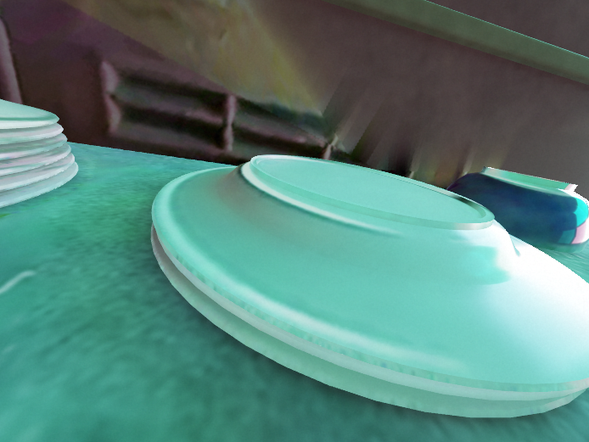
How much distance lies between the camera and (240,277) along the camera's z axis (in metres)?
0.069

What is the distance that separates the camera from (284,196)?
10.1 cm

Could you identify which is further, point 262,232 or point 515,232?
point 515,232

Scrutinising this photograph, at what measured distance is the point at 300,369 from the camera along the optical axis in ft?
0.199

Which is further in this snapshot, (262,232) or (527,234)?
(527,234)

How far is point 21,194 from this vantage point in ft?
0.379

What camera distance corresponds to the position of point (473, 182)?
24.7cm

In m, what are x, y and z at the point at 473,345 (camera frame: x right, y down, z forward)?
(0.047, 0.033, 0.062)

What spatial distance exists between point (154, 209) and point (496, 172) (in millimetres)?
306

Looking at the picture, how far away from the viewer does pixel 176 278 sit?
8.2 cm

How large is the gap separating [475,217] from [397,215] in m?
0.061

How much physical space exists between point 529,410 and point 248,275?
3.31 inches

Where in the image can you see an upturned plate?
[402, 266]

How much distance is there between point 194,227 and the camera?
91mm

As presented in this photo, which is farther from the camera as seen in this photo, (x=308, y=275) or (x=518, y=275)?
(x=518, y=275)

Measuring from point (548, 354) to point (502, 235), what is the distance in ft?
0.196

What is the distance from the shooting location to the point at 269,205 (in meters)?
0.099

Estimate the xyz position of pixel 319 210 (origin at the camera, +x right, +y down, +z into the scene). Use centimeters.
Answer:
(0.9, -0.4, 9.2)
